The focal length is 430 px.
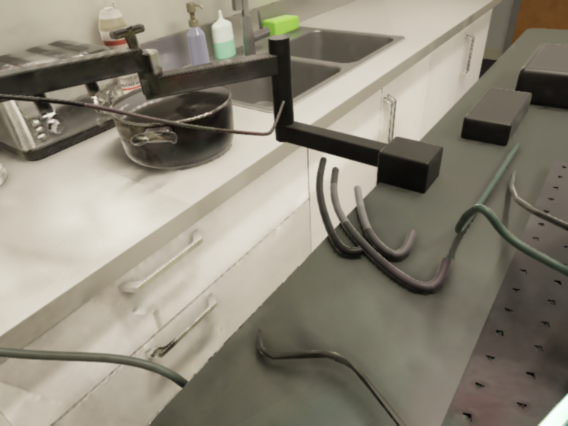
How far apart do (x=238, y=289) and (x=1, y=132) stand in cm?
62.2

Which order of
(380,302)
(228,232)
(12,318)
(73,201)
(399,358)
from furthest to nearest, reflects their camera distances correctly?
(228,232)
(73,201)
(12,318)
(380,302)
(399,358)

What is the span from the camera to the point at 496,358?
0.298 m

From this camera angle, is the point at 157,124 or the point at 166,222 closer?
the point at 166,222

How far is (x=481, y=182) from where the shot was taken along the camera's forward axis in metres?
0.504

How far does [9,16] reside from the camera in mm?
1004

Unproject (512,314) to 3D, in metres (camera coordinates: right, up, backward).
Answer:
(0.173, -0.077, -0.328)

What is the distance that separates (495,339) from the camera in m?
0.310

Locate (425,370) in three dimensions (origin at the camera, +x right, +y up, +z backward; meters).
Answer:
(0.101, -0.112, -0.309)

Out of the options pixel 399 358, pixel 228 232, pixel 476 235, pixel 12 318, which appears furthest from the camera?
pixel 228 232

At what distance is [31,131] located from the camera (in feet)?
2.948

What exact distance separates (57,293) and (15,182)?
0.389 meters

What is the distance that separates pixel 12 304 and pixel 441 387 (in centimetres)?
55.3

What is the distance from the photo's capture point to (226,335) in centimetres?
102.4

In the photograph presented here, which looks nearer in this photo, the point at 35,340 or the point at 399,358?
the point at 399,358

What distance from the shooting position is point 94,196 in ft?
2.616

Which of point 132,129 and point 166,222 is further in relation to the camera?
point 132,129

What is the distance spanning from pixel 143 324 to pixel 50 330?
180 millimetres

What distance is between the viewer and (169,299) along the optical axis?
2.696ft

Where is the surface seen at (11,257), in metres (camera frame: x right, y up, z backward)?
(-0.420, -0.068, -0.666)

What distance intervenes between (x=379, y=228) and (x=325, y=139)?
0.530ft

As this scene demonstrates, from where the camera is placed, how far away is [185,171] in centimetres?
85.4

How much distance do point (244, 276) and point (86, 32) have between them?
0.784 meters
